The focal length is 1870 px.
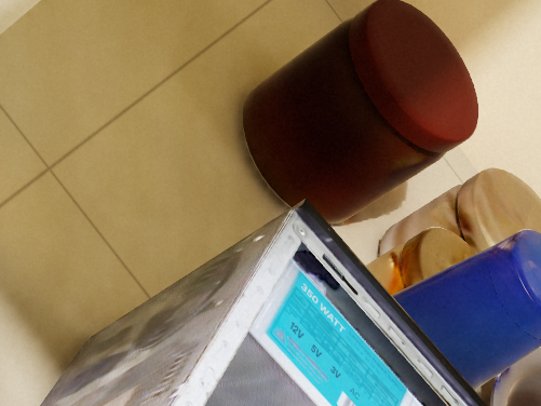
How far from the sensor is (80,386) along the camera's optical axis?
1.04 meters

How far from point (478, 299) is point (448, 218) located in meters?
0.22

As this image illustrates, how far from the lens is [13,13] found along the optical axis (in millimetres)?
970

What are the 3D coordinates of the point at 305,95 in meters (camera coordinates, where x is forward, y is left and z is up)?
(1.307, -0.024, 0.075)

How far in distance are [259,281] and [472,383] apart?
246mm

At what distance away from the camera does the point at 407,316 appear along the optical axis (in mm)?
1048

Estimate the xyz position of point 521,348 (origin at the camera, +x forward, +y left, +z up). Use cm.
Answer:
(114.5, -15.4, -8.9)

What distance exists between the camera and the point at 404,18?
132.8cm

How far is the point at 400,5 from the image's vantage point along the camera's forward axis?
1.33 m

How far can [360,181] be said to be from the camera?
4.325 ft

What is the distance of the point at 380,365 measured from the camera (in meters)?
1.04

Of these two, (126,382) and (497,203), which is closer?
(126,382)

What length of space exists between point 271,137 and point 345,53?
0.272ft

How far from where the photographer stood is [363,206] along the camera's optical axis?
1358 mm

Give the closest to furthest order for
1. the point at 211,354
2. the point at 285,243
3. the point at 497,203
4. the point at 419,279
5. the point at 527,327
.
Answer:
the point at 211,354 < the point at 285,243 < the point at 527,327 < the point at 419,279 < the point at 497,203

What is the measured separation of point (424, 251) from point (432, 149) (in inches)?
3.00

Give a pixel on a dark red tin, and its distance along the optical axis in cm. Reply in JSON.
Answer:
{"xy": [339, 140], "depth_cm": 129.7}

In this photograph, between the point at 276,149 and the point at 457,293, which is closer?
the point at 457,293
